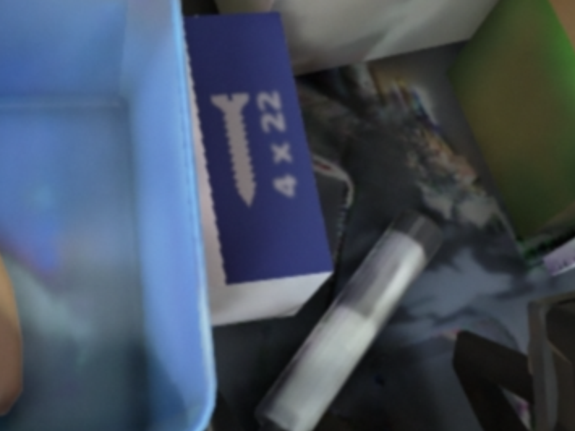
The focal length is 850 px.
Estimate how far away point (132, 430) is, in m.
0.204
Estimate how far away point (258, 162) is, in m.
0.237
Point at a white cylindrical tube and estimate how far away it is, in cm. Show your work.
Location: (331, 339)
Edge pixels: (296, 354), (343, 386)
Size in the image = √((343 - 296)² + (386 - 354)²) = 57 px
Actual size ≈ 1.7 cm
Distance = focal length · actual size / size in the image = 850 · 1.7 / 57 = 25.4 cm
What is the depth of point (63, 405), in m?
0.203
